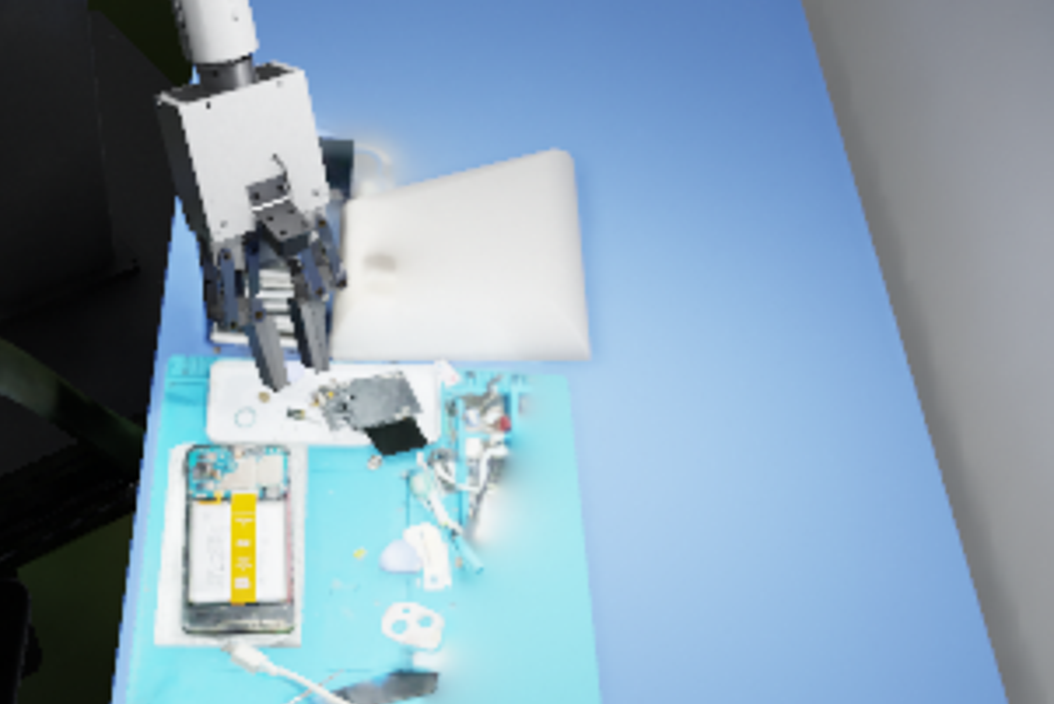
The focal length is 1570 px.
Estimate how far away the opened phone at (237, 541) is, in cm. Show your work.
Physical size ≈ 7.3 cm
Endpoints: (182, 541), (293, 541)
Apparent size = 293 - 182 = 111 px
Distance from the camera = focal length × physical size / apparent size = 1570 × 7.3 / 111 = 103.3 cm
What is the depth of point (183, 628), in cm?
100.9
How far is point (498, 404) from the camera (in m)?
1.197
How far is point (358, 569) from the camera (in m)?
1.074
